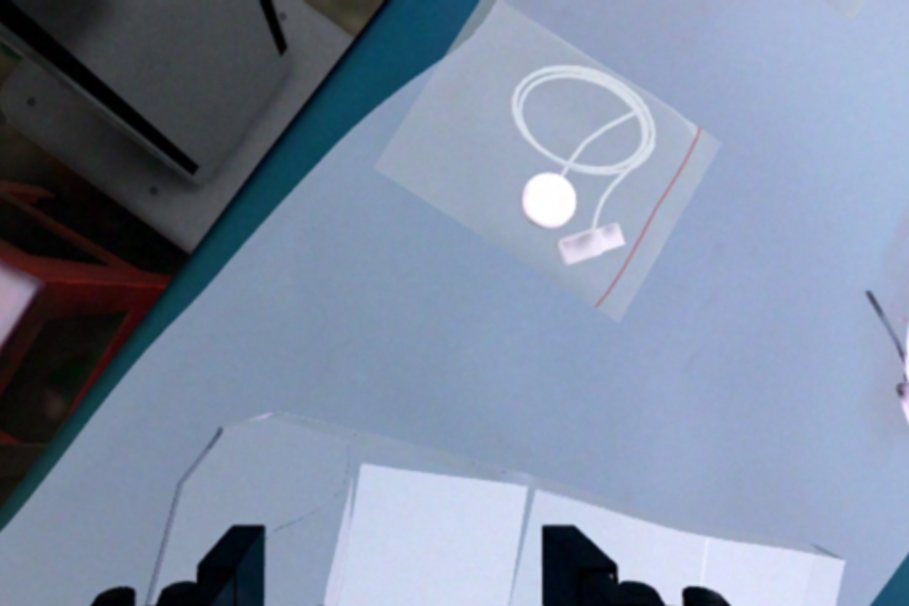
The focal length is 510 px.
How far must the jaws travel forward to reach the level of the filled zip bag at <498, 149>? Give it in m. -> Something like 0.147 m.
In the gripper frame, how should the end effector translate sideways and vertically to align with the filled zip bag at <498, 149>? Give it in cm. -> In the gripper's frame, pointing the fingers straight at the filled zip bag at <498, 149> calls for a shift of 5.4 cm to the right and 14.6 cm up.
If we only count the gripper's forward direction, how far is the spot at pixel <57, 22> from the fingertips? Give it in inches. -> It's 9.8 in.
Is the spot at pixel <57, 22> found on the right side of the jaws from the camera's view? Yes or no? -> No.
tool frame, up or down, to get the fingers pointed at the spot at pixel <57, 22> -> In the tool frame, pointing straight at the spot at pixel <57, 22> requires the gripper to move up.
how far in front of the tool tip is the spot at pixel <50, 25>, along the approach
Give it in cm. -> About 24.5 cm along the axis.
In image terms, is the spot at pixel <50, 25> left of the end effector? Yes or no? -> Yes.
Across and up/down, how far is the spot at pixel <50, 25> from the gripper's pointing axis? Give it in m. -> In the gripper's frame, pointing the fingers straight at the spot at pixel <50, 25> calls for a shift of 0.242 m to the left and 0.271 m up.
